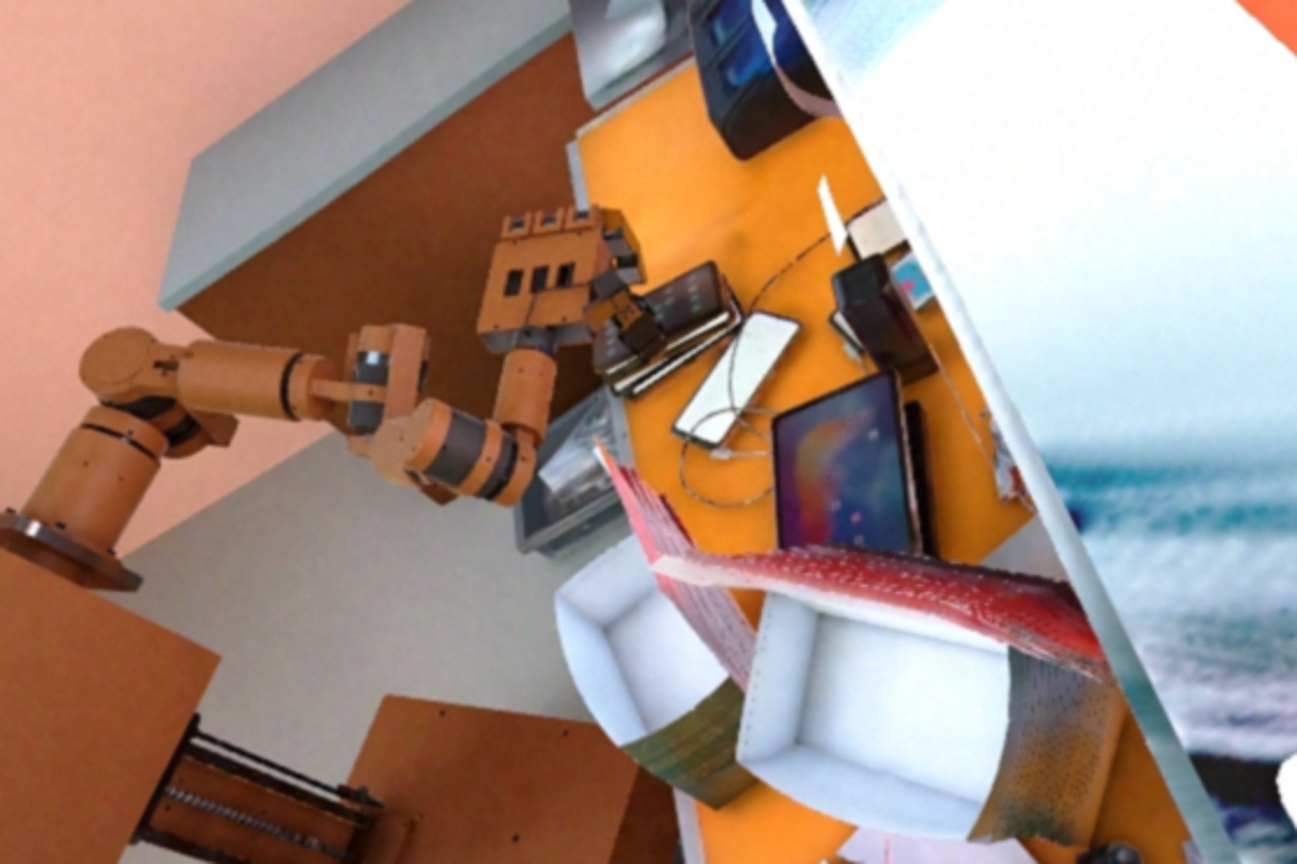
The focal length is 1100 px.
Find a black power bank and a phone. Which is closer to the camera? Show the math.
Black power bank: pixel (876, 320), depth: about 101.3 cm
Phone: pixel (767, 343), depth: about 120.1 cm
Compare the depths: 101.3 < 120.1
Closer: black power bank
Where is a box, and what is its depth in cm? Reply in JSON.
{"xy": [655, 648], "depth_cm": 95.6}
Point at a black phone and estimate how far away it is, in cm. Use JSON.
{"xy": [706, 289], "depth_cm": 123.5}
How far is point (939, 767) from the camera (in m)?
0.704
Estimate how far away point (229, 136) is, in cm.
247.0
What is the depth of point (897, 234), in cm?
119.2
